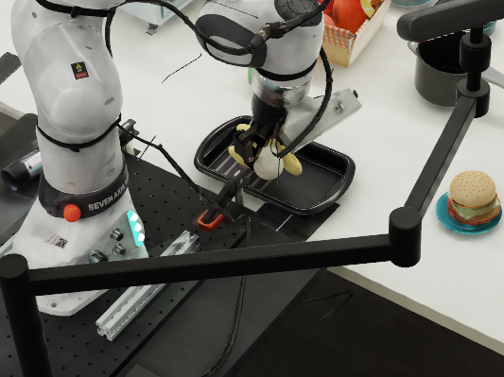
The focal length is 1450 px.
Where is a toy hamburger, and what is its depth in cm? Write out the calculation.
Location: (463, 204)
Opposite edges: (467, 171), (478, 224)
Apparent span = √((478 − 467)² + (224 − 171)²) = 54 px
Actual span ≈ 8.3 cm
Depth = focal length × actual span / apparent span = 1450 × 8.3 / 54 = 222.9 cm
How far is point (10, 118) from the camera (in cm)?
367.4
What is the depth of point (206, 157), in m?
2.35
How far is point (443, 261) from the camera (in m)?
2.15
